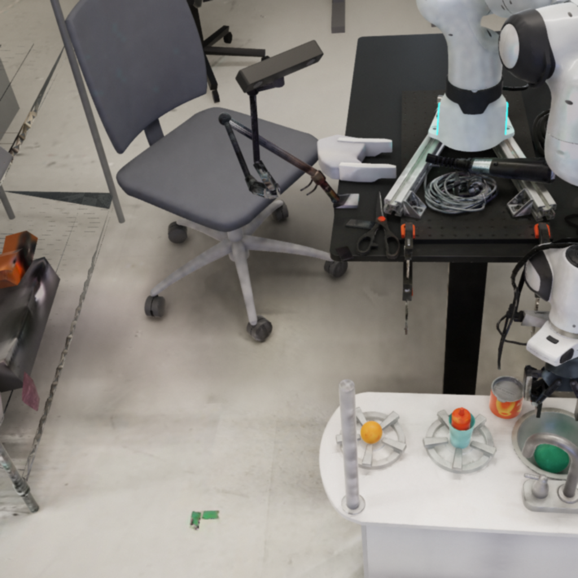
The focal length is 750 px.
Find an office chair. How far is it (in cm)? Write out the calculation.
Pixel: (150, 72)
Endpoints: (73, 7), (272, 329)
Apparent span = √((272 − 73)² + (329 − 7)²) = 379 px
True span ≈ 106.2 cm
Distance from the camera = focal length × true span ÷ apparent span = 750 × 106.2 ÷ 379 = 210.2 cm
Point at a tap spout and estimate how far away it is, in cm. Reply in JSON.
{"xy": [556, 440], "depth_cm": 127.6}
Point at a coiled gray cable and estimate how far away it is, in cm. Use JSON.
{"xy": [447, 205], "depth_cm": 157.6}
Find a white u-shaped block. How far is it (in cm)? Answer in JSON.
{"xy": [337, 153], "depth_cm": 174.3}
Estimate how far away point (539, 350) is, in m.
1.278
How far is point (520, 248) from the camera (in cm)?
150.0
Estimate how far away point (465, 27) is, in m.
1.451
